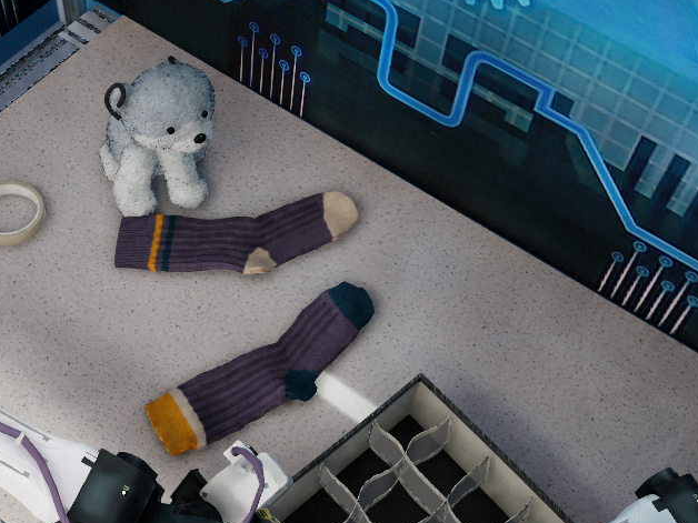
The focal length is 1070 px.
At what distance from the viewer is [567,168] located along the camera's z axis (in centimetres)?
133.8

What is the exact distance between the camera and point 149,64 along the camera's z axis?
161.2 centimetres

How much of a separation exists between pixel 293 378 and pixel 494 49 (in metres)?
0.469

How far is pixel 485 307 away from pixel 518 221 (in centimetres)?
12.9

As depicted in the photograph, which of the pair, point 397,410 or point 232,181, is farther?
point 232,181

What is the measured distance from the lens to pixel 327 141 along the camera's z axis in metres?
1.564

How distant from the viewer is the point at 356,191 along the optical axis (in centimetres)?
151.8

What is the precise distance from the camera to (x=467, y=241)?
4.882 ft

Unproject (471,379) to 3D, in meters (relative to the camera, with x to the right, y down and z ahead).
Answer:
(0.157, 0.151, 1.367)

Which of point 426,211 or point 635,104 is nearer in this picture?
point 635,104

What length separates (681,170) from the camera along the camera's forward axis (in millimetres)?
1233

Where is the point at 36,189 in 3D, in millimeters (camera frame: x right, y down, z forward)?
(-429, -99, 1464)

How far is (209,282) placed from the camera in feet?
4.622

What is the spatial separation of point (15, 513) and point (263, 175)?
571 mm

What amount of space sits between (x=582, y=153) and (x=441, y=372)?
1.072 feet

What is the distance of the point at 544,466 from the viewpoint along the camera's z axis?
1.309m
